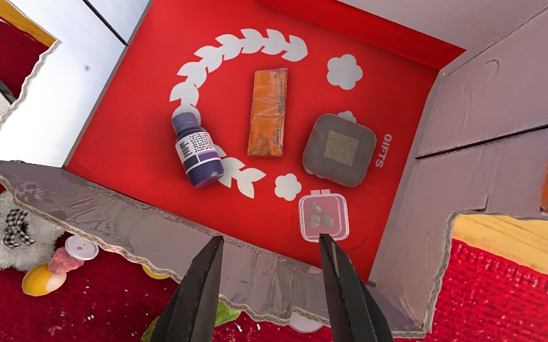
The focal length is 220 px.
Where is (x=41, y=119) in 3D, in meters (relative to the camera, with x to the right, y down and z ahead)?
(-0.164, -0.036, 0.153)

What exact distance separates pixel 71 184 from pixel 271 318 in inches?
6.80

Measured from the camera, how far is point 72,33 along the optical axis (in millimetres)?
151

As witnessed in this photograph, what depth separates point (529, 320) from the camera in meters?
0.187

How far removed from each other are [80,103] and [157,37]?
8.5cm

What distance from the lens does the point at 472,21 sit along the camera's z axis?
0.502ft

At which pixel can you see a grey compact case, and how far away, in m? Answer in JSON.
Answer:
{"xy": [342, 142], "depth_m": 0.169}

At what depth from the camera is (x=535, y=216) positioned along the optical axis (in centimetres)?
9.4

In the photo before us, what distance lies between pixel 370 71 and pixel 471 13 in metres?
0.070

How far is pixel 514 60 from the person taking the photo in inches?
5.36

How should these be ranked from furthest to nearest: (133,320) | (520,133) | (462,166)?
(133,320)
(462,166)
(520,133)

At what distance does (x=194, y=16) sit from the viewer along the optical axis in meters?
0.197

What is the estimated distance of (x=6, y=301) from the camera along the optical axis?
17.8 centimetres

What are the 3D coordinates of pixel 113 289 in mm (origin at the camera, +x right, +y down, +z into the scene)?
(-133, 99, 181)

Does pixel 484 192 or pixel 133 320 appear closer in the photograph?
pixel 484 192

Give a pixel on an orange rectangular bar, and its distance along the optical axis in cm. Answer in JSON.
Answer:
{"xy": [265, 137], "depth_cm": 18.2}

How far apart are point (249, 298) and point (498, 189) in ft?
0.494

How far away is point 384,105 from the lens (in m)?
0.195

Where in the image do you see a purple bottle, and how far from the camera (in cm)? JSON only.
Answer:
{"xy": [199, 174], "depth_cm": 15.5}

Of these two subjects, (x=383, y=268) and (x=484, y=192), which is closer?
(x=484, y=192)
